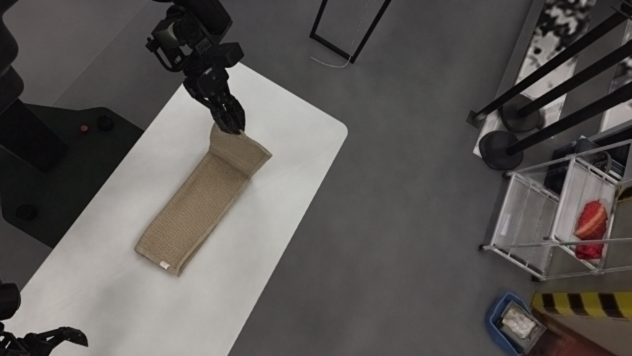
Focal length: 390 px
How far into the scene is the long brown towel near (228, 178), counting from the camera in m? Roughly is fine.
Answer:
1.3 metres
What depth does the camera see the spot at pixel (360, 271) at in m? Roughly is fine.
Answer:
2.2 metres
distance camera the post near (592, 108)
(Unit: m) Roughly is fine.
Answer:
2.0 metres
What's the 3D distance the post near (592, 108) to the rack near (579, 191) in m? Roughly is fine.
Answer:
0.4 metres
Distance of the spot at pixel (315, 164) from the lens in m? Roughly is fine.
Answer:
1.4 metres
